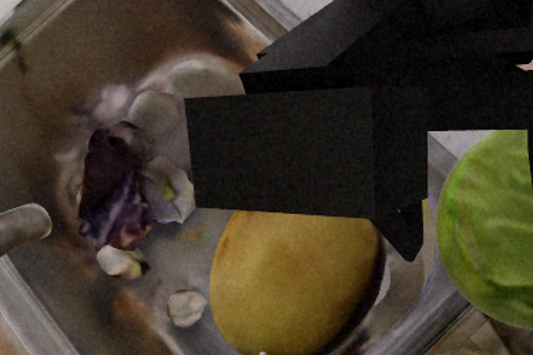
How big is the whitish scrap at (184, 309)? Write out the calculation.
Physical size ≈ 4.3 cm
Opposite edges: (176, 325), (194, 291)
Apparent size = sqrt((194 - 176)^2 + (325 - 291)^2) = 38 px
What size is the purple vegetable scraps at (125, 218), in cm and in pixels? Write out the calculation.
Physical size ≈ 8.3 cm
Opposite edges: (92, 245), (147, 202)
Apparent size = sqrt((147 - 92)^2 + (245 - 202)^2) = 70 px
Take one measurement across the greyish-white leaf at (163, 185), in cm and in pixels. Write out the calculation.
Physical size ≈ 8.7 cm
Opposite edges: (151, 161), (182, 222)
Apparent size = sqrt((182 - 151)^2 + (222 - 161)^2) = 68 px
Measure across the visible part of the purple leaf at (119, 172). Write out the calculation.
Physical size ≈ 6.9 cm
Opposite edges: (82, 165), (140, 177)
Apparent size = sqrt((140 - 82)^2 + (177 - 165)^2) = 59 px
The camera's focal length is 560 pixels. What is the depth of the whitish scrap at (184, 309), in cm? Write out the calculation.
Distance from the camera = focal length * physical size / apparent size = 560 * 4.3 / 38 = 63.4 cm
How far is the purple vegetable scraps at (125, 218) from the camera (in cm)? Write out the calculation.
Distance from the camera = focal length * physical size / apparent size = 560 * 8.3 / 70 = 66.4 cm
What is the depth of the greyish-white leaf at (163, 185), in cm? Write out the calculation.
Distance from the camera = focal length * physical size / apparent size = 560 * 8.7 / 68 = 71.6 cm
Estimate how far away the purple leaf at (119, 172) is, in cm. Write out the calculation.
Distance from the camera = focal length * physical size / apparent size = 560 * 6.9 / 59 = 65.5 cm
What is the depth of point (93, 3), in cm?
58.1
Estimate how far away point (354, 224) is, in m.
0.53
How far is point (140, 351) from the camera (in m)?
0.56
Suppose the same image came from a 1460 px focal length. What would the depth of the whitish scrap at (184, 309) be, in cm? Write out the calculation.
Distance from the camera = focal length * physical size / apparent size = 1460 * 4.3 / 38 = 165.2 cm
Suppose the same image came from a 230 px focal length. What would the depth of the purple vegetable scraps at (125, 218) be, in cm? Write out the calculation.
Distance from the camera = focal length * physical size / apparent size = 230 * 8.3 / 70 = 27.3 cm
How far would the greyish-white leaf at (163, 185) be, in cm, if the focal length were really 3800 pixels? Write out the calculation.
Distance from the camera = focal length * physical size / apparent size = 3800 * 8.7 / 68 = 486.2 cm
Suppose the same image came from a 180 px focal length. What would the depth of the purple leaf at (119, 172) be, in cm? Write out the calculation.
Distance from the camera = focal length * physical size / apparent size = 180 * 6.9 / 59 = 21.1 cm
